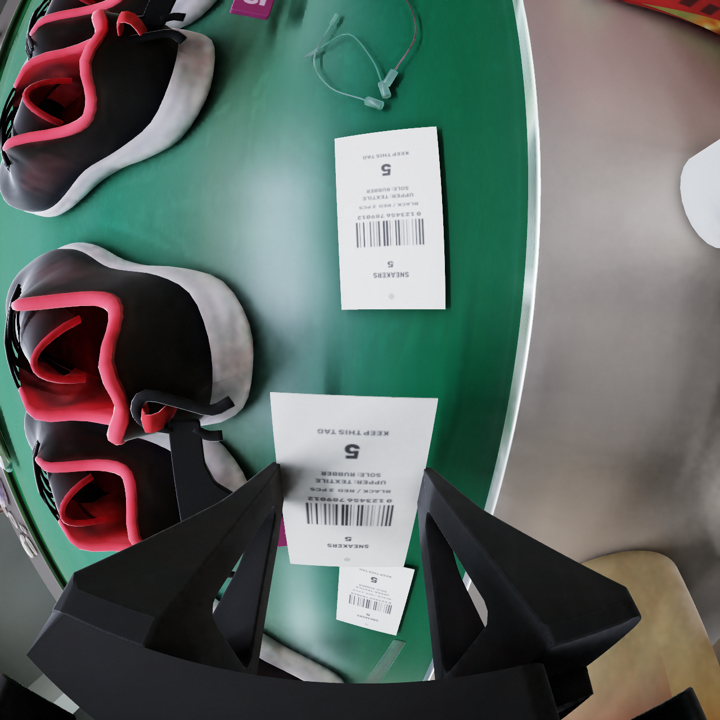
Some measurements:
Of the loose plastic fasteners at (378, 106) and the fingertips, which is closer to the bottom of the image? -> the fingertips
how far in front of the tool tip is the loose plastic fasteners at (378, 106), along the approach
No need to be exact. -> approximately 8cm
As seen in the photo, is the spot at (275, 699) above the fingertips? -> no
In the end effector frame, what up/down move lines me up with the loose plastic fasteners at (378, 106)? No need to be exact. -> up 13cm
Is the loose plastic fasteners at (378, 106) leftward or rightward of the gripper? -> right
